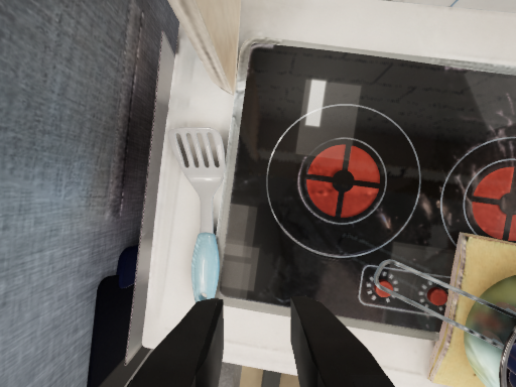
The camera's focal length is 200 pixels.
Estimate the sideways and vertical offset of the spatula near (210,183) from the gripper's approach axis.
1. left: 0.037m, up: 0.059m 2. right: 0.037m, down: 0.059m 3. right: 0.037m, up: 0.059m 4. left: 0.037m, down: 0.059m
1.
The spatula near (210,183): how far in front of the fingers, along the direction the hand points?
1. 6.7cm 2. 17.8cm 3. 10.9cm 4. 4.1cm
1.
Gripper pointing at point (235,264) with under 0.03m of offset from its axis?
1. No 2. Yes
2.
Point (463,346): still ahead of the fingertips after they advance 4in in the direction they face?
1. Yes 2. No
2.
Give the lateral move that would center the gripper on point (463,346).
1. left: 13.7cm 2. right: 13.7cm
2.
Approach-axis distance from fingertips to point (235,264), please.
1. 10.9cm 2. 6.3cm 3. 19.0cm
2.
